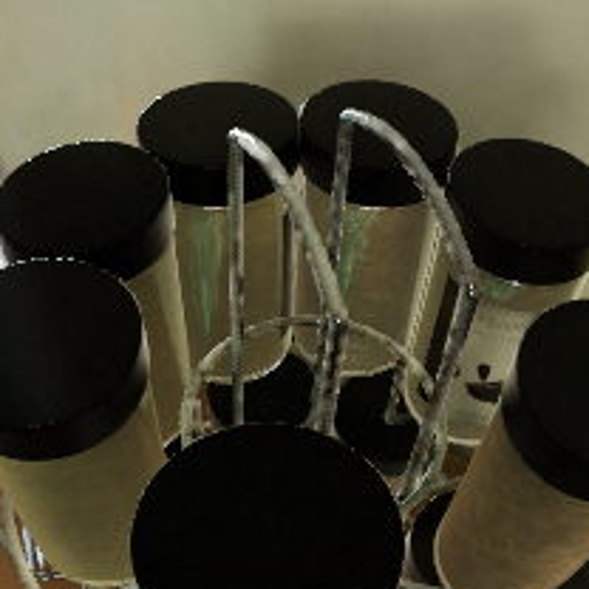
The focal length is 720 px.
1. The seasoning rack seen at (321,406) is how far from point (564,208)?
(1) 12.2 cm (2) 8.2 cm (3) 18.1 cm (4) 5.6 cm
(2)
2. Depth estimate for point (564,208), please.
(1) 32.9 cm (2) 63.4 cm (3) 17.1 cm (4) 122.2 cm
(3)
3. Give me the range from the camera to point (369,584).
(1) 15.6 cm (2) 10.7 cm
(2)
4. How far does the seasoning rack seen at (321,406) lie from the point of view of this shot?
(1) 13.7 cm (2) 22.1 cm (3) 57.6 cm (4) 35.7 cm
(1)
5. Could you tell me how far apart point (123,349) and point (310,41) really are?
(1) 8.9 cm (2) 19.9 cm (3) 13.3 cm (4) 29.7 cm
(2)
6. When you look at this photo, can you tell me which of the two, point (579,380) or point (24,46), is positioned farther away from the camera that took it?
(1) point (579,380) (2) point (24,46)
(2)
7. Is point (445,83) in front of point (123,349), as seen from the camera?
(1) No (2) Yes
(1)
